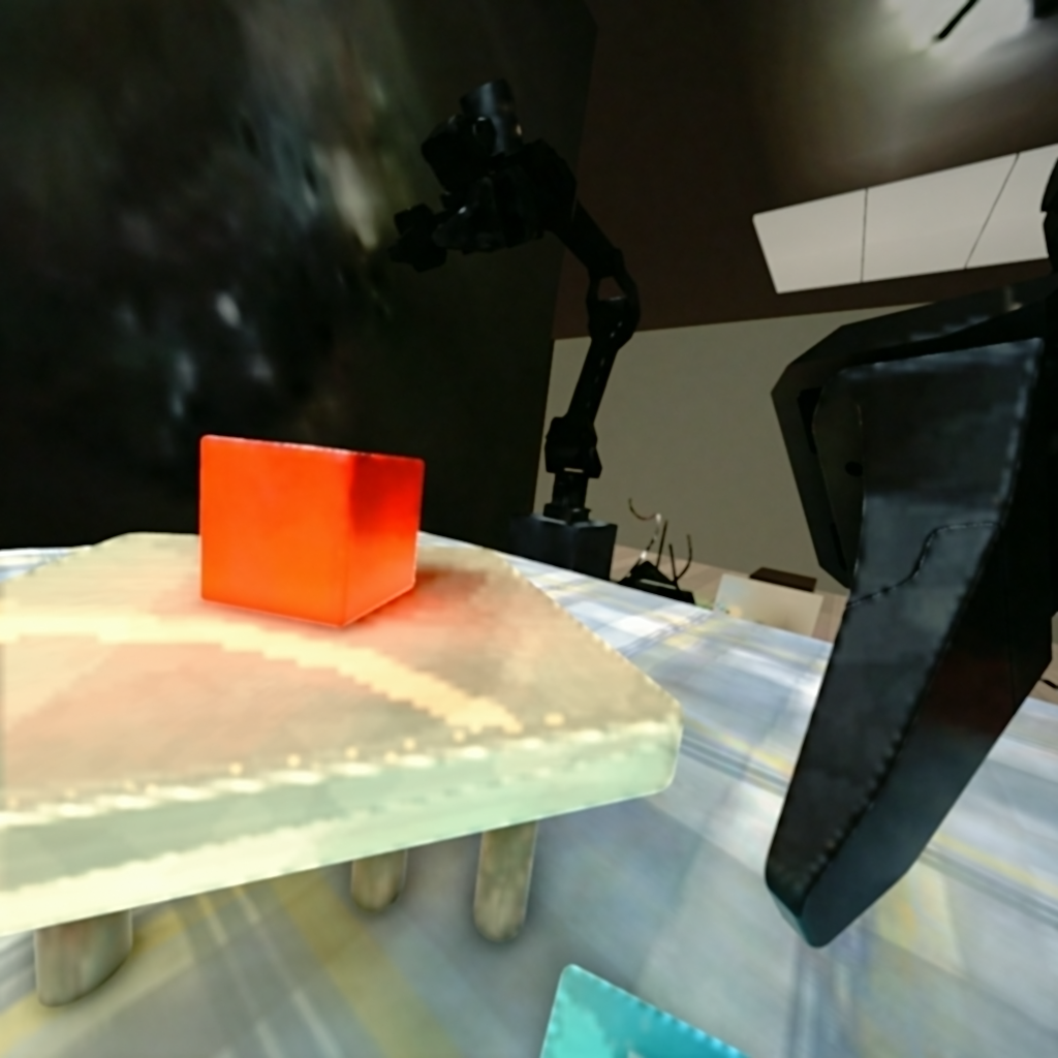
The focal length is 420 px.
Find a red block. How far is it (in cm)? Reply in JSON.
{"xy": [280, 555], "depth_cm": 7.4}
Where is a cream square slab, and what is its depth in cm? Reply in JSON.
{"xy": [127, 756], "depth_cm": 4.0}
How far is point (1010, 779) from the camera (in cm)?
13.6
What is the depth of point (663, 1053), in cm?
3.8
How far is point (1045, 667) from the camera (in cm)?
7.3
